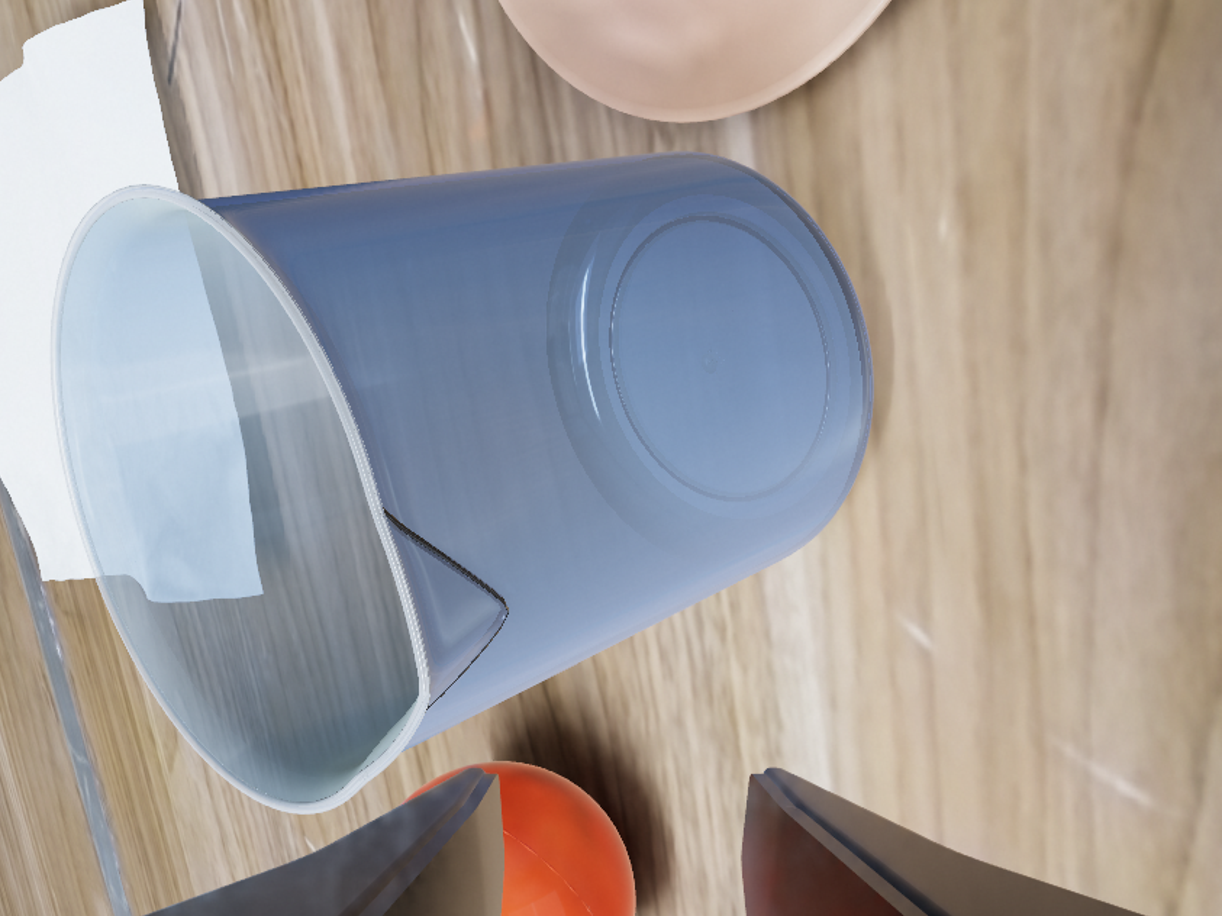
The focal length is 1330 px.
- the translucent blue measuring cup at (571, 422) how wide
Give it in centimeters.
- ~6.6 cm
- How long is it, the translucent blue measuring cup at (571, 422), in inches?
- ~4.4 in
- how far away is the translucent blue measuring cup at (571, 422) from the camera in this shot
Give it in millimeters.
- ~151 mm
